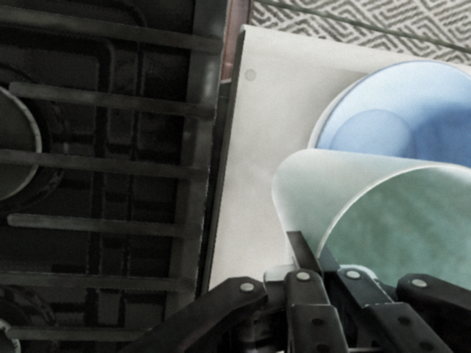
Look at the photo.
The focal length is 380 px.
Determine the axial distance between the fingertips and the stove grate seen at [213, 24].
roughly 158 millimetres
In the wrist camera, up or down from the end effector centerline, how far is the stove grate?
up 114 millimetres
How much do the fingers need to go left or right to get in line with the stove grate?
left 43 millimetres
